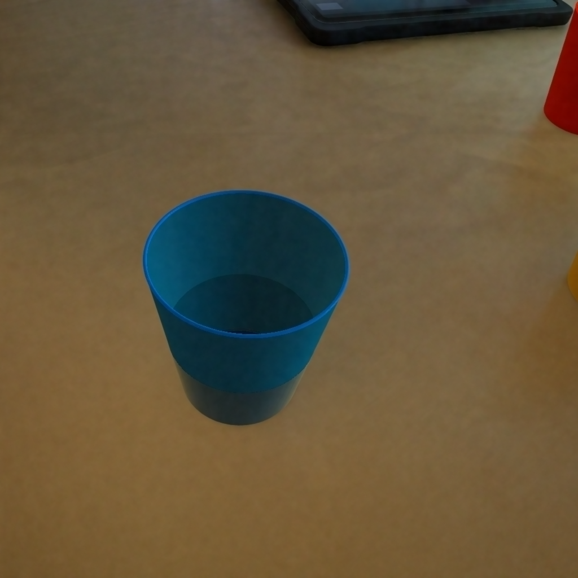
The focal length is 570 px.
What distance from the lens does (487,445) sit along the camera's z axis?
273 millimetres

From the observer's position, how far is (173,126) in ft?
1.386

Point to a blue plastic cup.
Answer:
(249,330)

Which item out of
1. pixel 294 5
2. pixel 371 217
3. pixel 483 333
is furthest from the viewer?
pixel 294 5

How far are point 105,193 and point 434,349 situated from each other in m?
0.223

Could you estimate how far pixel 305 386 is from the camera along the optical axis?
0.933ft

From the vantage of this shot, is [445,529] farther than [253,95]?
No

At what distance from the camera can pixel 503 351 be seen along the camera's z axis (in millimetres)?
312

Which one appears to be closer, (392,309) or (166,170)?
(392,309)

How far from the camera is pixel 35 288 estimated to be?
30.8 centimetres

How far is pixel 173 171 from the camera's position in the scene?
38.7 centimetres

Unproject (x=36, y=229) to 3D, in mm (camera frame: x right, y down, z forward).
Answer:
(-149, -35, 338)

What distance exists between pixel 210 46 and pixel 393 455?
0.399 meters

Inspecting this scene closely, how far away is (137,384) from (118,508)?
0.196ft

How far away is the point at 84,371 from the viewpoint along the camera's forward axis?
278mm

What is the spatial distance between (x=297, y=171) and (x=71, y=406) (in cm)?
22.0

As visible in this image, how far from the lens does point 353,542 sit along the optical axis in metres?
0.237

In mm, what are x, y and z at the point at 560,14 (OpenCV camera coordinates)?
(286, -289, 605)
